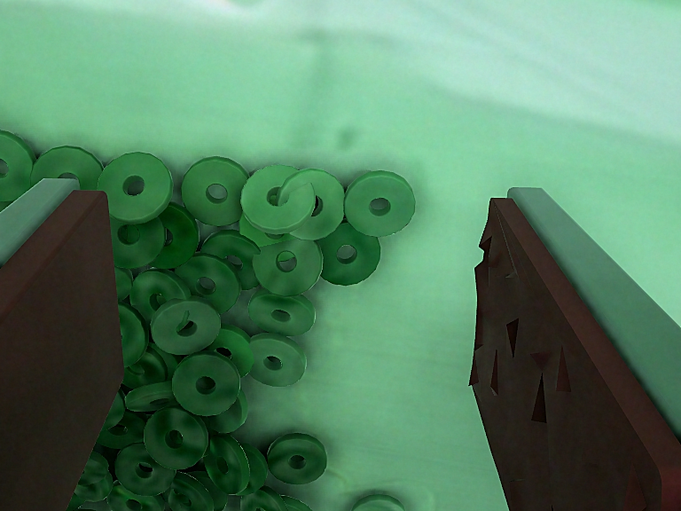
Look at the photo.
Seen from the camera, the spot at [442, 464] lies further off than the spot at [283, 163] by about 2.4 centimeters.
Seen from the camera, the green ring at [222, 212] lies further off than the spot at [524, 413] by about 4.9 centimeters.
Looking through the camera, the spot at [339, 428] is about 13.0 centimeters away.
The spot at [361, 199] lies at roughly 10.7 centimeters from the camera.
